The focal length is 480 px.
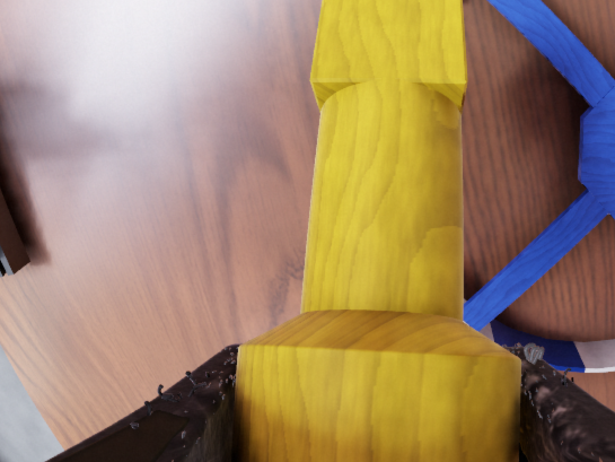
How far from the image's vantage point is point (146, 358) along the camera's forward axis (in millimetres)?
317

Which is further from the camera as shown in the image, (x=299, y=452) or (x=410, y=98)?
(x=410, y=98)

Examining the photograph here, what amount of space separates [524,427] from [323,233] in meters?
0.048

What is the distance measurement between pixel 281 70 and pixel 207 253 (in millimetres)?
111

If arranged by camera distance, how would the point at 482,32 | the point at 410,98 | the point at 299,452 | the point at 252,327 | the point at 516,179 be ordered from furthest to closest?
the point at 252,327 → the point at 516,179 → the point at 482,32 → the point at 410,98 → the point at 299,452

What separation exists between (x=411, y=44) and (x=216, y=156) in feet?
0.570

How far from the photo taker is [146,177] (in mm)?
263

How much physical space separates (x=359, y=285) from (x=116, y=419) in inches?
13.94

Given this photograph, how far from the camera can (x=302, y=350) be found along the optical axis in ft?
0.218

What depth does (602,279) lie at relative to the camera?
0.230 metres

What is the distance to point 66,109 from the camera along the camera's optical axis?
10.13 inches

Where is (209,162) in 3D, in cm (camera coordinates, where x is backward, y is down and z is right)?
(-25.1, -3.6, -5.2)

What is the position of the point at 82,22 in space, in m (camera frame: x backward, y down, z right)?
(-0.235, -0.113, -0.130)

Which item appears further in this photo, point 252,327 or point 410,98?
point 252,327

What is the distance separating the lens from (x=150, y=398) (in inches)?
13.12

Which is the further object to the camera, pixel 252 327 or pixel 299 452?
pixel 252 327

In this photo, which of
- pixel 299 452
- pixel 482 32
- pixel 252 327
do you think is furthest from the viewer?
pixel 252 327

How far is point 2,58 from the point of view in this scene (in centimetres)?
25.4

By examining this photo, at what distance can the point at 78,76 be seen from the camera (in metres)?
0.248

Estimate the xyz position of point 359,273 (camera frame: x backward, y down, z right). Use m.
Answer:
(-0.078, 0.007, 0.008)

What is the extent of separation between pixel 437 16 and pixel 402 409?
7.6 centimetres

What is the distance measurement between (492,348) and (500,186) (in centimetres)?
17.2

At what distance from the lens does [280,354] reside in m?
0.069
